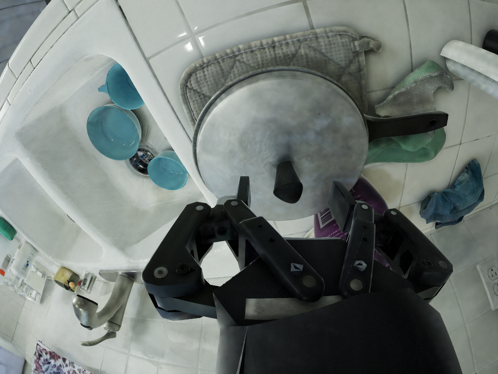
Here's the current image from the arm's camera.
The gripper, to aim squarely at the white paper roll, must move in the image up.
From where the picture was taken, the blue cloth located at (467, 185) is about 0.254 meters away.
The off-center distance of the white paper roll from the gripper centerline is 0.192 meters right.
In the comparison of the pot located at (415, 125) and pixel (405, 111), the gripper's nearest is the pot located at (415, 125).
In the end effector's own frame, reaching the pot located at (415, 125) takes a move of 0.133 meters right, 0.054 meters up and 0.032 meters forward.
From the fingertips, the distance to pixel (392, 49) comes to 0.190 meters.
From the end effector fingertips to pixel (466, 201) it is 0.370 meters.
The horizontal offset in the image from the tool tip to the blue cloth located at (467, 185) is 0.345 meters right.
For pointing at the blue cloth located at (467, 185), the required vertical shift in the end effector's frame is down.
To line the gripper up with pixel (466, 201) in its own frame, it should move 0.356 meters right and 0.065 meters down.
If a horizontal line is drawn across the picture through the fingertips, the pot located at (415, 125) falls above it.
